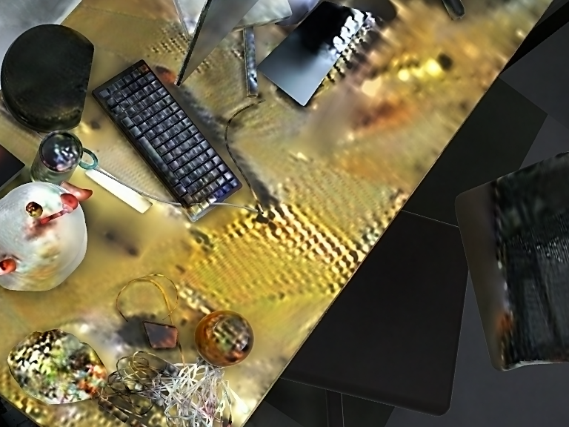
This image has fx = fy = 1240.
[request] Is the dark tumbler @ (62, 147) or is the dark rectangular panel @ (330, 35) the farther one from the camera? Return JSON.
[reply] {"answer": "dark rectangular panel"}
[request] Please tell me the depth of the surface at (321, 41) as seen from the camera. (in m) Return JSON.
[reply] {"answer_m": 2.64}
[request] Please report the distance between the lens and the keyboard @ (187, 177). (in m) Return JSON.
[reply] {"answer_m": 2.43}
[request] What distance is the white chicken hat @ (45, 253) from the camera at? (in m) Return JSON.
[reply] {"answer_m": 2.17}
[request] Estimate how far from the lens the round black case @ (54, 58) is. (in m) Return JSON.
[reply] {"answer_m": 2.37}
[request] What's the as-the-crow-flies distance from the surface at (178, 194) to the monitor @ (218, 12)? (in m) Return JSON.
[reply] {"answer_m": 0.41}
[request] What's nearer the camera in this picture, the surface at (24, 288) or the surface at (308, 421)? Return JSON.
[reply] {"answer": "surface at (24, 288)"}
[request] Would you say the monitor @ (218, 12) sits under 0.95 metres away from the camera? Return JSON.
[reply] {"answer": false}
